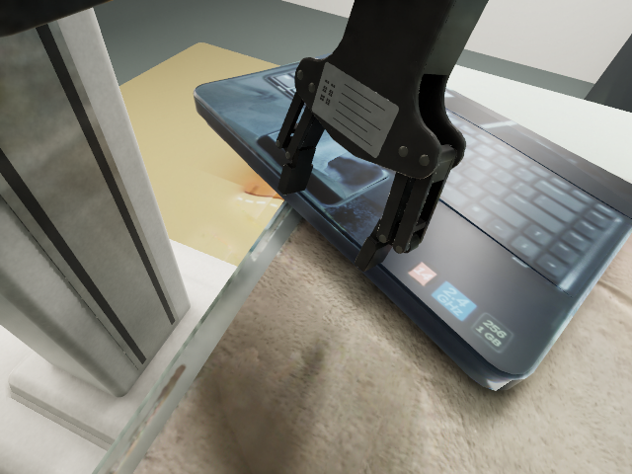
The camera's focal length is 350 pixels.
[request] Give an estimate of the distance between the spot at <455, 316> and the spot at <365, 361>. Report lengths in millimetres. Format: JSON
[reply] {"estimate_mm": 56}
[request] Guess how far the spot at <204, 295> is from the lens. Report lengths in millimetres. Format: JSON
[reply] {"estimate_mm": 690}
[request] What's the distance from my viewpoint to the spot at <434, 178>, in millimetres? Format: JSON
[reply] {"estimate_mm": 146}
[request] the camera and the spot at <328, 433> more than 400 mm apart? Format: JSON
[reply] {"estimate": false}
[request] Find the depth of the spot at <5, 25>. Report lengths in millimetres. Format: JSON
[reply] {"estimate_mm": 123}
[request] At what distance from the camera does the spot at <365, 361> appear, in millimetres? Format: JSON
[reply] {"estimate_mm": 197}
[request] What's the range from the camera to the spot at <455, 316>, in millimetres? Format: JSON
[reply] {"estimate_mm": 195}
